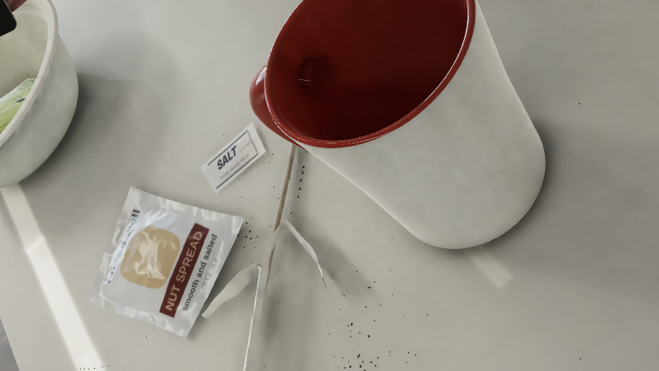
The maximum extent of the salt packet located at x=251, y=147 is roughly 1.5 inches.
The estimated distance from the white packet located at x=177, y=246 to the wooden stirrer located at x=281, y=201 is 2.6 inches.
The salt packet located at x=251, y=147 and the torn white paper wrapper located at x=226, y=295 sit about 3.8 inches from each other.
